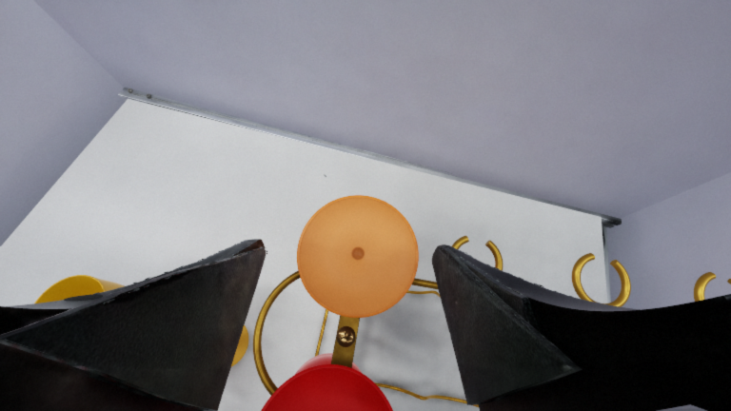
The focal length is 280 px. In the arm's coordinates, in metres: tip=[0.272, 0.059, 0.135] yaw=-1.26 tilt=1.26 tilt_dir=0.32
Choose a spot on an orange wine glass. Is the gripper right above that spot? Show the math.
Orange wine glass: at (357, 248)
Spot straight below the gripper: (352, 257)
Error right in the image ≈ 0.003 m
Error up in the image ≈ 0.006 m
Image right, in the arm's axes = (cos(yaw), sin(yaw)) = (cos(-1.26), sin(-1.26)) = (0.306, -0.952)
Image up, in the arm's axes = (-sin(yaw), cos(yaw)) = (0.952, 0.306)
Move = error right · image right + error up · image up = 0.003 · (0.306, -0.952) + 0.006 · (0.952, 0.306) = (0.007, -0.001) m
Target = tip + move = (0.272, 0.059) + (0.007, -0.001) = (0.279, 0.058) m
Length of the move = √(0.007² + (-0.001)²) = 0.007 m
Lined up (within 0.02 m)? 0.007 < 0.02, so yes
